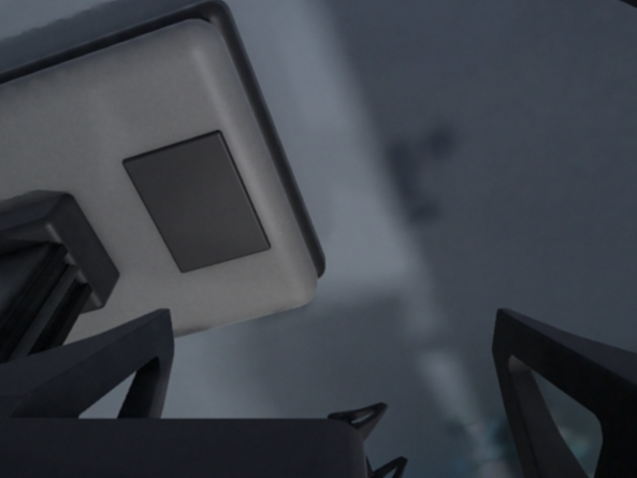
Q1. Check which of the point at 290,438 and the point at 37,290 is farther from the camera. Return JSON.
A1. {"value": "point at 37,290"}

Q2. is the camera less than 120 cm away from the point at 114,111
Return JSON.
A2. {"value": true}

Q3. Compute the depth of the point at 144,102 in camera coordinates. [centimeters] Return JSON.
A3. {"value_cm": 81.3}

